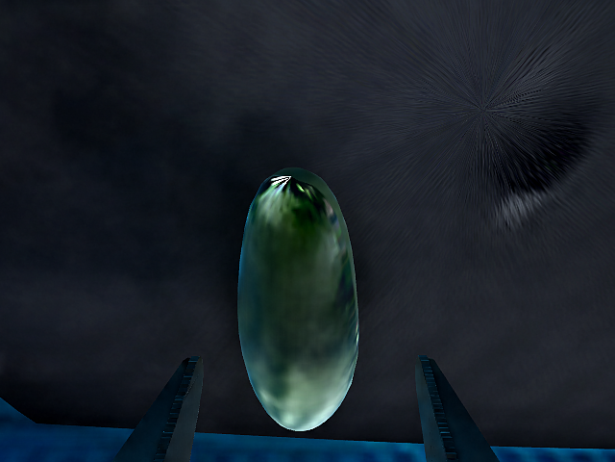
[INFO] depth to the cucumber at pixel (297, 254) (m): 0.090
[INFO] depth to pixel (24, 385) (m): 0.149
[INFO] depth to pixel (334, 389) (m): 0.118
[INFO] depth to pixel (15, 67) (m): 0.108
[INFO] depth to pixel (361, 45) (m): 0.104
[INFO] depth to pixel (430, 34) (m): 0.103
